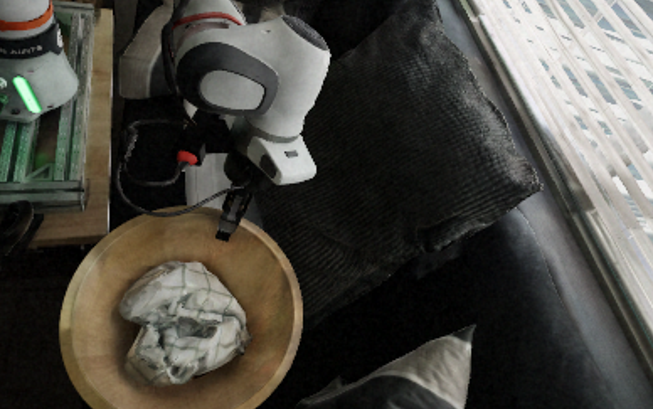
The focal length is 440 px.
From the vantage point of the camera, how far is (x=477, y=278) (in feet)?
2.957

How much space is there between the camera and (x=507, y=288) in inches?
34.17

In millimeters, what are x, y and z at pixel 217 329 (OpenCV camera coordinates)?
(-157, 181, 666)

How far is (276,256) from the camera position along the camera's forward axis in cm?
69.9

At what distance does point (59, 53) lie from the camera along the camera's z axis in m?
0.747

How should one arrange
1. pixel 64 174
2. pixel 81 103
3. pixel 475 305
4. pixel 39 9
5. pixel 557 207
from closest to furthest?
pixel 39 9 < pixel 64 174 < pixel 81 103 < pixel 475 305 < pixel 557 207

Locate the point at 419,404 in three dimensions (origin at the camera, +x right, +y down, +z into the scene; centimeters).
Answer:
(14.0, 29.7, 67.3)

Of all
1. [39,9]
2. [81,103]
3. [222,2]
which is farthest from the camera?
[81,103]

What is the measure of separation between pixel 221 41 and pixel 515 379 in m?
0.777

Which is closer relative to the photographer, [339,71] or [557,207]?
[339,71]

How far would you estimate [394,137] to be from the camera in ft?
2.724

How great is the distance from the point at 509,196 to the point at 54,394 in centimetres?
125.5

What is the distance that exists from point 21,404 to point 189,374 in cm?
86.6

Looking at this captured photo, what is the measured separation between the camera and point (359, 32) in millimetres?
1441

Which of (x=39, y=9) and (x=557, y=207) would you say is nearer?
(x=39, y=9)

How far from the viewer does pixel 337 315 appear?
108.9cm

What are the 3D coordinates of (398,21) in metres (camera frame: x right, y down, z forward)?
(0.164, -0.420, 0.987)

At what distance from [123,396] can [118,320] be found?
124 millimetres

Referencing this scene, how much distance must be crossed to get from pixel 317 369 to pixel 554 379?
1.576 ft

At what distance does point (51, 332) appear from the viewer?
1314 millimetres

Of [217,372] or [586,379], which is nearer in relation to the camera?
[217,372]

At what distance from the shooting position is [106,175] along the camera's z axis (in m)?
0.801

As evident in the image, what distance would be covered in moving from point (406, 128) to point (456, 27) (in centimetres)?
70.0
